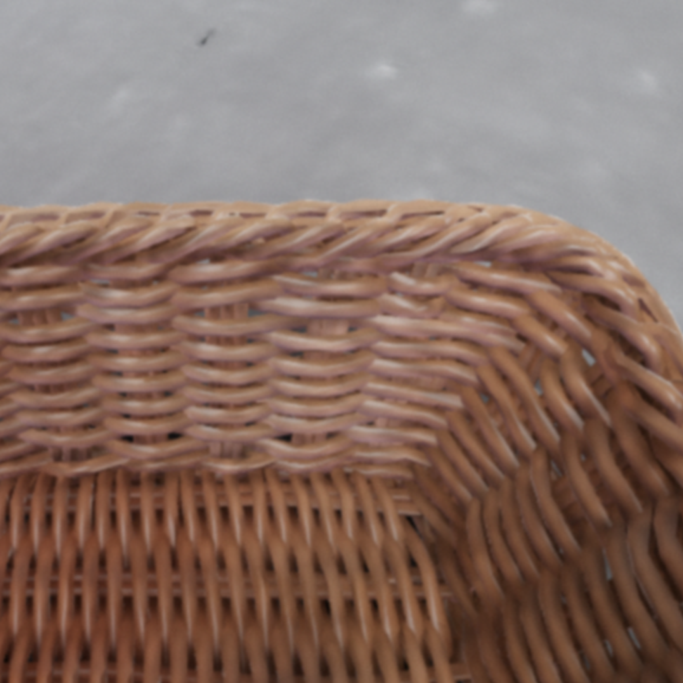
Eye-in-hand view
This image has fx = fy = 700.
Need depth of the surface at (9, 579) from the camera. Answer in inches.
5.4 in
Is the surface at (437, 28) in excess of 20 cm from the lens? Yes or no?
Yes
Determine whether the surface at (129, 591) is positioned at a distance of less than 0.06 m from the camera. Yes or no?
No
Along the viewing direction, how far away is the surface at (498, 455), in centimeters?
15.0 cm
